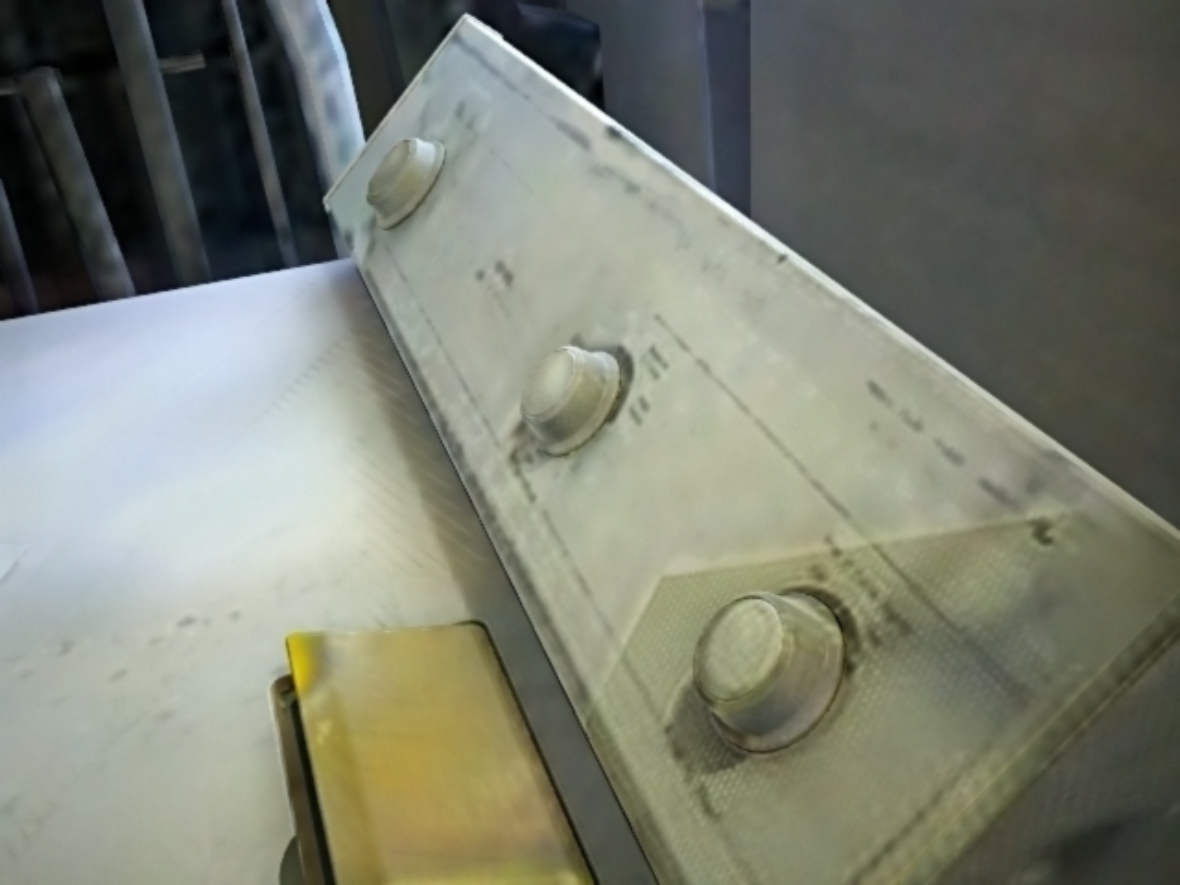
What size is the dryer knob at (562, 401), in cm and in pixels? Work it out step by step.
Actual size ≈ 4.6 cm
Edges: (533, 431), (610, 355)
Size in the image = √((610 − 533)² + (431 − 355)²) = 108 px
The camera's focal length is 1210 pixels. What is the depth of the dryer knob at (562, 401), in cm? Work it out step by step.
Depth = focal length × actual size / size in the image = 1210 × 4.6 / 108 = 51.5 cm
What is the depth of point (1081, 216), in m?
0.739
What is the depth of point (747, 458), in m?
0.420
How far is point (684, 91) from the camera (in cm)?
124.5
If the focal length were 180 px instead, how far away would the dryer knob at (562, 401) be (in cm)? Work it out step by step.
Depth = focal length × actual size / size in the image = 180 × 4.6 / 108 = 7.7 cm
